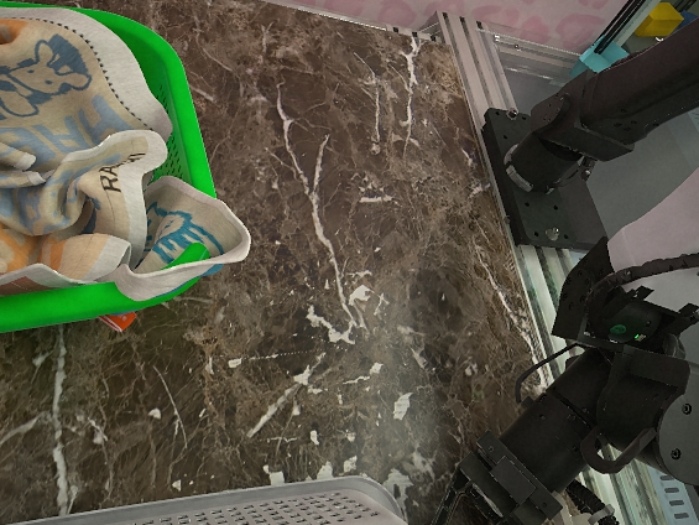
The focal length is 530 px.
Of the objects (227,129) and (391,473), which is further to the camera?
(227,129)

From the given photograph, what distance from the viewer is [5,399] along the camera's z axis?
368mm

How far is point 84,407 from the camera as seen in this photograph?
1.250ft

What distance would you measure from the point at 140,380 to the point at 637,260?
1.196 feet

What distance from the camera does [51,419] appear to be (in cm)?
37.1

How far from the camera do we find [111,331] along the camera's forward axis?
16.23 inches

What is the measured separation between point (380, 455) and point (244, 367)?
0.130 meters

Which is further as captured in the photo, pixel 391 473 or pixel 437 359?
pixel 437 359

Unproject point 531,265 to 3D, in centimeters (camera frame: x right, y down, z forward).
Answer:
(20.3, 0.3, 59.4)

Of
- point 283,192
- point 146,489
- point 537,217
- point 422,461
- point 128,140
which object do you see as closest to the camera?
point 146,489

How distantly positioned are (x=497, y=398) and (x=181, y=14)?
1.765 feet

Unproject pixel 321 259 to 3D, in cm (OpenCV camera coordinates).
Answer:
(-2.7, -0.3, 50.6)

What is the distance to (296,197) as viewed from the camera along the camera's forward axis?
0.532 m

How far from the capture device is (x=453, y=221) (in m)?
0.587

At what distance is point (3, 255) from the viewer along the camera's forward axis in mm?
367

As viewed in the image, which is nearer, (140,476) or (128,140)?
(140,476)

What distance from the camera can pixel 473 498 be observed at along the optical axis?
0.388m

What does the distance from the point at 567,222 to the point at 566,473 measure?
1.055 feet

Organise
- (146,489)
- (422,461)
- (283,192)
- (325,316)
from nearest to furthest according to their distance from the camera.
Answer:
(146,489)
(422,461)
(325,316)
(283,192)

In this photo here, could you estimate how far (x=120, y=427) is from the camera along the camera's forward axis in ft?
1.253

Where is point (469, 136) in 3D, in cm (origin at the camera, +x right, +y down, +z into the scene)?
(15.2, -15.9, 66.9)

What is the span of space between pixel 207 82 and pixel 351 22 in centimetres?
24.4

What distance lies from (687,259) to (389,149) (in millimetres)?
347
